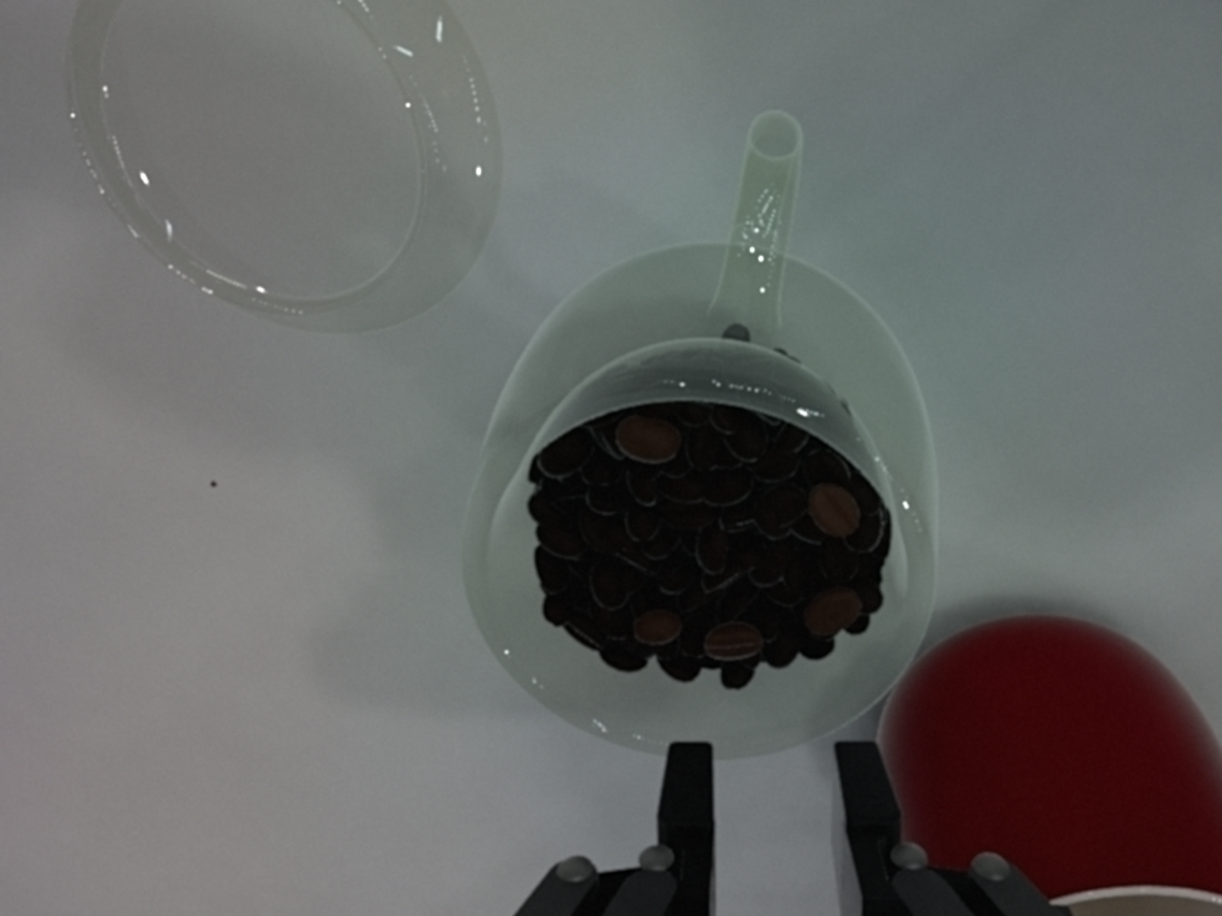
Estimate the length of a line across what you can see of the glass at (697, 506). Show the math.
Actual size ≈ 9.9 cm
Edges: (592, 278), (807, 742)
Apparent size = √((807 - 592)² + (742 - 278)²) = 511 px
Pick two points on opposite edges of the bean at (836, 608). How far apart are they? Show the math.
Actual size ≈ 1.2 cm
Edges: (805, 624), (858, 598)
Apparent size = √((858 - 805)² + (624 - 598)²) = 59 px
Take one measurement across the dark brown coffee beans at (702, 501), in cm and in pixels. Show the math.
Actual size ≈ 1.9 cm
Edges: (664, 521), (754, 475)
Apparent size = √((754 - 664)² + (521 - 475)²) = 101 px
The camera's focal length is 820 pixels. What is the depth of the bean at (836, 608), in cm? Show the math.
Distance = focal length · actual size / apparent size = 820 · 1.2 / 59 = 16.7 cm
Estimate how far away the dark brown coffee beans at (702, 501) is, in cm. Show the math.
Distance = focal length · actual size / apparent size = 820 · 1.9 / 101 = 15.4 cm
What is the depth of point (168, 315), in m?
0.209
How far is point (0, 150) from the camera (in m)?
0.191
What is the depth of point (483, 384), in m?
0.213
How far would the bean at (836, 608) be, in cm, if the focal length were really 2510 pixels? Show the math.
Distance = focal length · actual size / apparent size = 2510 · 1.2 / 59 = 51.1 cm
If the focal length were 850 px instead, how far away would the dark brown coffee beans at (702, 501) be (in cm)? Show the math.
Distance = focal length · actual size / apparent size = 850 · 1.9 / 101 = 16.0 cm
